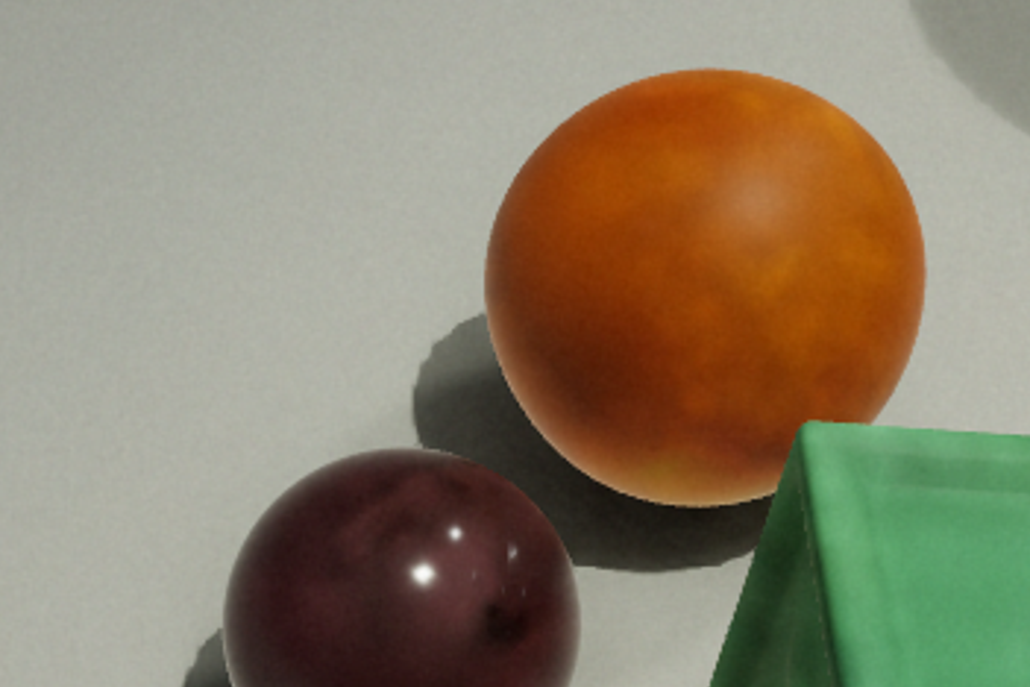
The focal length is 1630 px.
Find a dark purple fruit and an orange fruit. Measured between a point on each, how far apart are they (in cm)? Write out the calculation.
Dark purple fruit: pixel (380, 667), depth ≈ 21.3 cm
Orange fruit: pixel (635, 274), depth ≈ 24.0 cm
Gap in the image plane ≈ 6.8 cm
Depth gap = 24.0 − 21.3 = 2.7 cm
Total distance = √(gap in the image plane² + depth gap²) = √(6.8² + 2.7²) = 7.3 cm
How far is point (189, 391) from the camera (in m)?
0.303
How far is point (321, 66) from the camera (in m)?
0.372
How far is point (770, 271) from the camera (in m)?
0.236
